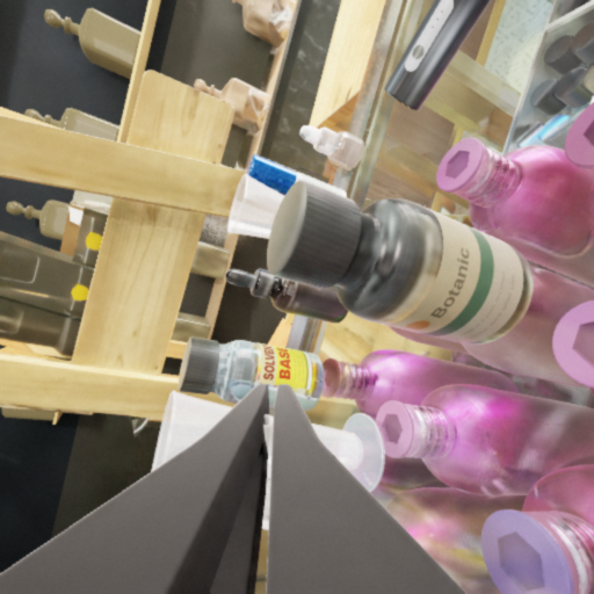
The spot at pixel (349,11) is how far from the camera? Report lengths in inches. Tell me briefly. 24.0 inches, roughly.
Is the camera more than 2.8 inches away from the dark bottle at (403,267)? yes
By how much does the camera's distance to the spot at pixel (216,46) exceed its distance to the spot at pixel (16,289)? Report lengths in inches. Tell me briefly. Around 27.5 inches deeper.
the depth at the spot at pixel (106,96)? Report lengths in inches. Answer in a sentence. The camera is 39.3 inches from the spot at pixel (106,96).
